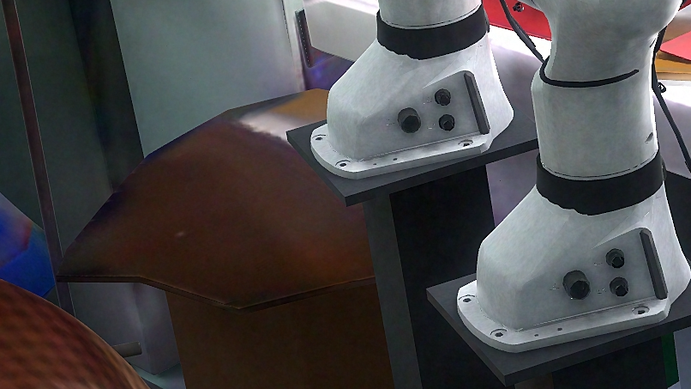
In this image, the depth of the spot at 503,172 is roughly 334 cm.
Between the spot at 140,87 and the spot at 120,275, the one closer to the camera is the spot at 120,275.
The spot at 147,90 is at a depth of 387 cm.
From the spot at 140,87 to the spot at 503,172 it is 75 cm.
The spot at 525,349 sits 245 cm from the camera.
